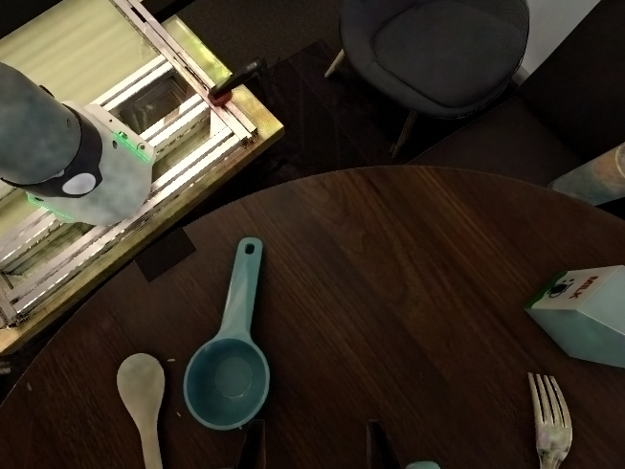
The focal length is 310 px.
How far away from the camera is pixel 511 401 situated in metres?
0.259

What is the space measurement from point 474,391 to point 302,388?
140 millimetres

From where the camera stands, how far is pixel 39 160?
12.90 inches

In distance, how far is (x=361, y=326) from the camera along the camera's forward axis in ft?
0.878

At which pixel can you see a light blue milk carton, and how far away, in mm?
(596, 332), 219 mm

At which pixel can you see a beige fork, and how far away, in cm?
[550, 457], 24.1 cm

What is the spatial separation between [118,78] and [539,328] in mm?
760

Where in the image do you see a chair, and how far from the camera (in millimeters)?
(443, 2), 1085 millimeters

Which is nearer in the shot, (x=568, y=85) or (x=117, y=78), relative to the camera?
(x=117, y=78)

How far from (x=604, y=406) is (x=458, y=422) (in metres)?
0.119

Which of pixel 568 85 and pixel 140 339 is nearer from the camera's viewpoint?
pixel 140 339

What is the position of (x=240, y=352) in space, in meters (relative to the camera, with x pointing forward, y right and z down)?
(0.257, -0.060, 0.097)

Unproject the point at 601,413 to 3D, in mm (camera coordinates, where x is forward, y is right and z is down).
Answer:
(258, 231, 144)

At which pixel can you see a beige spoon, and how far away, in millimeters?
[133, 375], 251 millimeters

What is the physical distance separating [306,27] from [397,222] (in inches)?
67.93

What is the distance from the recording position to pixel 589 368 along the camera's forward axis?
26.5 centimetres

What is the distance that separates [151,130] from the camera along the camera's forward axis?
20.73 inches

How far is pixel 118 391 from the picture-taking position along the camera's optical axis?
25.2cm

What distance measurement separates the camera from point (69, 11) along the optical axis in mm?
613

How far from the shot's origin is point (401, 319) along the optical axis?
27.0 cm

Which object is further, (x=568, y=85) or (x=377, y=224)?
(x=568, y=85)

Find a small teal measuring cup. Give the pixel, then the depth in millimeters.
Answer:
(233, 362), 256 millimeters
